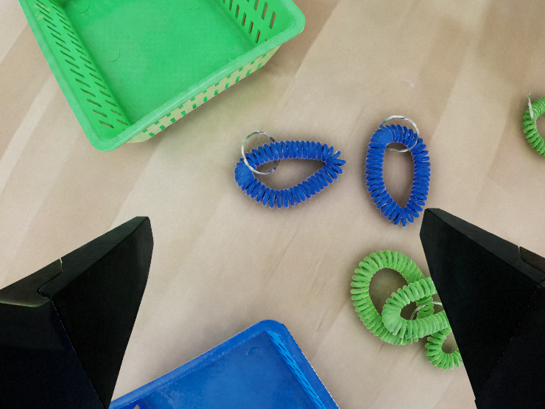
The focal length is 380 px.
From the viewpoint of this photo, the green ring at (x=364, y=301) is eight inches away.
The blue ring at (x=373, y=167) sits nine inches from the camera.
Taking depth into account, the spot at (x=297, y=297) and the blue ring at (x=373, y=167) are three inches apart.
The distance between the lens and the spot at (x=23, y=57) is eight inches.
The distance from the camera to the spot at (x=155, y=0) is nine inches.
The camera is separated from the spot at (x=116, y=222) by eight inches.
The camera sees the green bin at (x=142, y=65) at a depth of eight inches.
